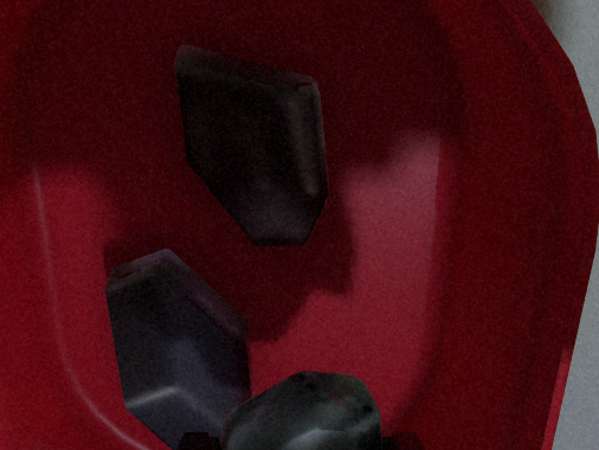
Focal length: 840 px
Say how far the spot at column 85, row 346 is from the spot at column 329, row 394. Give it in mm. 97 millimetres.
How far into the scene is the spot at column 186, row 113, counting from the camera? Give it in mm. 187 millimetres.
the spot at column 85, row 346 vs the spot at column 329, row 394, which is further away The spot at column 85, row 346.
What's the depth of the spot at column 443, row 154 in this frame? Give it in mm. 209 millimetres.
I'm checking: the spot at column 140, row 317 further than 300 millimetres from the camera? (yes/no) No.
